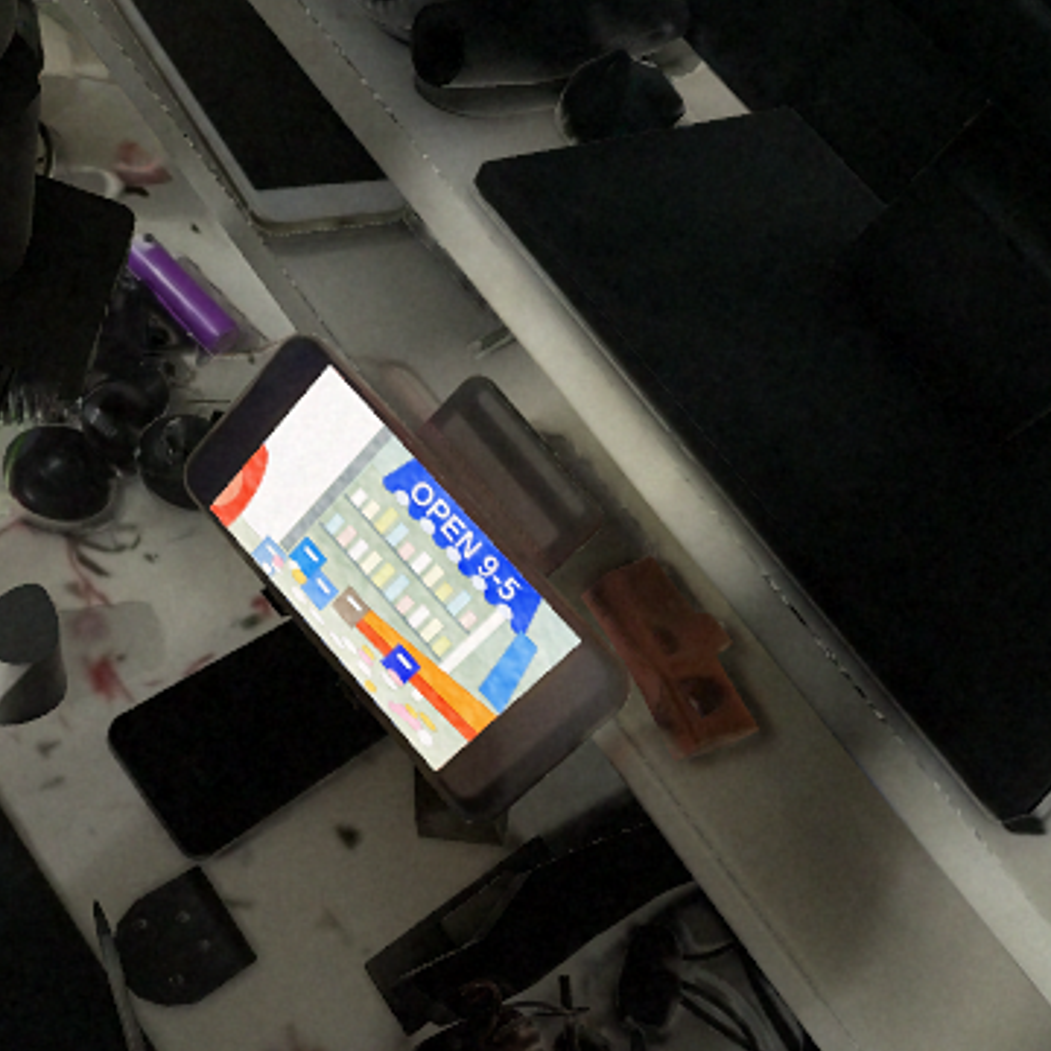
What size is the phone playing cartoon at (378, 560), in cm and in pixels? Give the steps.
Physical span ≈ 16.6 cm
Edges: (233, 403), (562, 761)
Apparent span = √((562 - 233)² + (761 - 403)²) = 486 px
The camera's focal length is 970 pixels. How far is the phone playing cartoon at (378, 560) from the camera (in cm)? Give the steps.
Depth = focal length × physical span / apparent span = 970 × 16.6 / 486 = 33.1 cm
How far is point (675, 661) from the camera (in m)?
0.332
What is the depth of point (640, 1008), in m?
0.395
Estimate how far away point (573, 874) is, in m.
0.405
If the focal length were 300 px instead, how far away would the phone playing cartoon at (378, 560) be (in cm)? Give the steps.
Depth = focal length × physical span / apparent span = 300 × 16.6 / 486 = 10.2 cm
